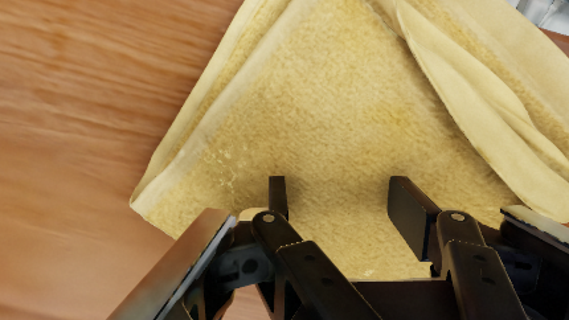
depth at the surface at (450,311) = 86 mm
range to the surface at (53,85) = 163 mm
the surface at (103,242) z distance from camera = 198 mm
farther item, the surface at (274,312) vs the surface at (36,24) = the surface at (36,24)
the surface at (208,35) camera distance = 157 mm
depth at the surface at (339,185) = 159 mm
